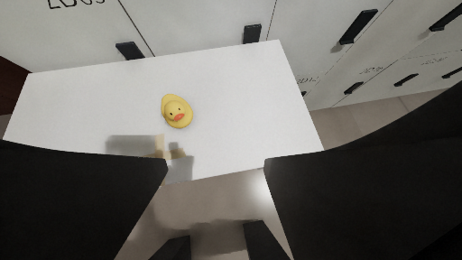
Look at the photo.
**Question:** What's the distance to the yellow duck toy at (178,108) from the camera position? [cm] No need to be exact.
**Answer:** 30 centimetres

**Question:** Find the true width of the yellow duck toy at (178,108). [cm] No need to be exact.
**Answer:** 8 centimetres

